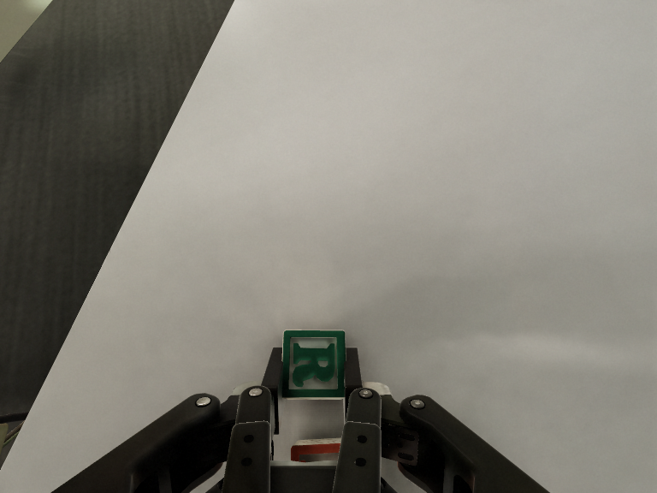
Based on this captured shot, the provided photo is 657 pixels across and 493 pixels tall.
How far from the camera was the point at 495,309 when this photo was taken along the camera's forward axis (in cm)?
21.4

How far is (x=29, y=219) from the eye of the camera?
4.754 feet

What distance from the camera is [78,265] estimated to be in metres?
1.37

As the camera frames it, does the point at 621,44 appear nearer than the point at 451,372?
No

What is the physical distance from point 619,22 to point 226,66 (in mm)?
344

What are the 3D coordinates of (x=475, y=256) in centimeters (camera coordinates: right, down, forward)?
(9.2, 0.6, 22.8)

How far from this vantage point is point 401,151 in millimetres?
262

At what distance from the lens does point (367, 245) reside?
232mm

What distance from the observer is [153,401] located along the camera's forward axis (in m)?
0.20

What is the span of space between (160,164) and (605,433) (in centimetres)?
31.3

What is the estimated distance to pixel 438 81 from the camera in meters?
0.29

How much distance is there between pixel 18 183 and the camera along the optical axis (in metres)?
1.52

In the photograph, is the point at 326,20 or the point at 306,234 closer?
the point at 306,234

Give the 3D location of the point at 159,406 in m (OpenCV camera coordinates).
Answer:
(-0.090, 0.086, 0.194)

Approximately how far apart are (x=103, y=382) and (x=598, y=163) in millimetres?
347

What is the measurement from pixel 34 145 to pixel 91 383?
6.223 feet

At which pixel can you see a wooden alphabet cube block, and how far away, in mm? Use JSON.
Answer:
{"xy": [316, 353], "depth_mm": 168}

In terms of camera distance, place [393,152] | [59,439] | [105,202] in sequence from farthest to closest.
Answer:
[105,202] → [393,152] → [59,439]
